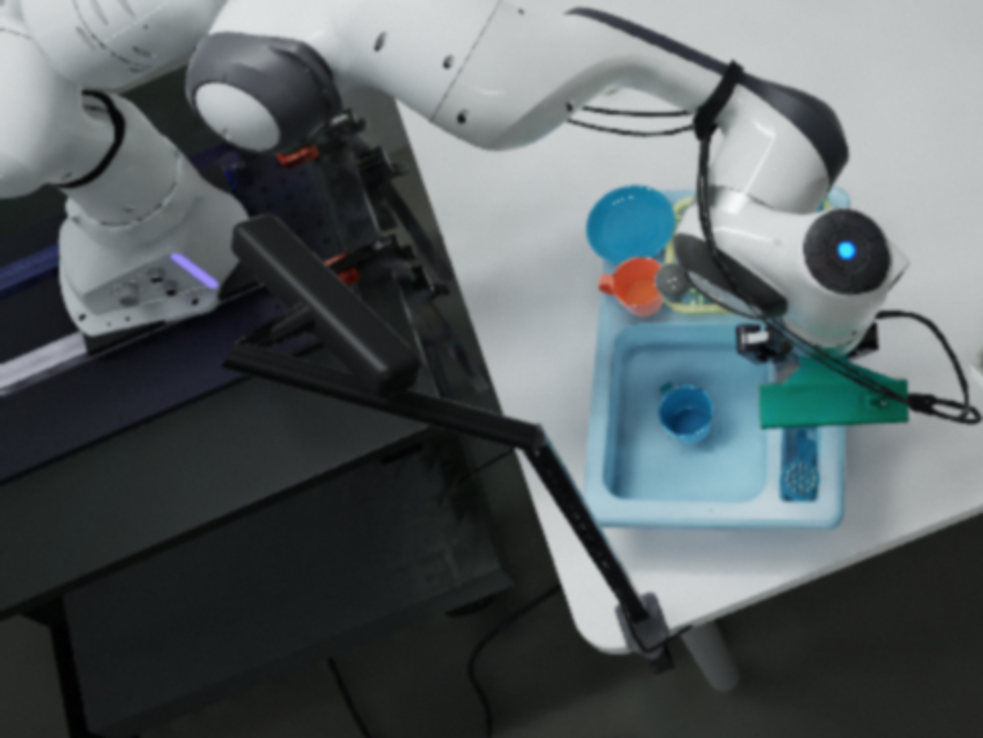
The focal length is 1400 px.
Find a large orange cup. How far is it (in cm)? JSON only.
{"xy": [626, 285], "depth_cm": 151.1}
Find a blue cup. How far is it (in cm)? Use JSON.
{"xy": [683, 416], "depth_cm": 152.3}
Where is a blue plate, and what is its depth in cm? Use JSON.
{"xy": [630, 219], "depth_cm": 154.8}
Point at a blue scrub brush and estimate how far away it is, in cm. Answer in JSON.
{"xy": [796, 473], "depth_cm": 141.7}
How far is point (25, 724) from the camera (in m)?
2.27
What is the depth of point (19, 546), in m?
1.52
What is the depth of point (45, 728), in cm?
226.6
